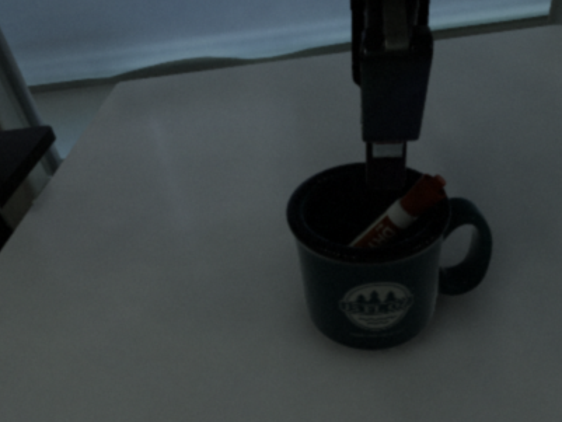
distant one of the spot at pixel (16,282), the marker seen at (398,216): The spot at pixel (16,282).
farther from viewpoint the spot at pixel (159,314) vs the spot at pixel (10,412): The spot at pixel (159,314).
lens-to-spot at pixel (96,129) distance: 68.3 cm.
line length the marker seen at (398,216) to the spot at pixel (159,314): 20.3 cm.
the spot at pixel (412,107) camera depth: 20.5 cm.
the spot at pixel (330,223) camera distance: 36.0 cm.
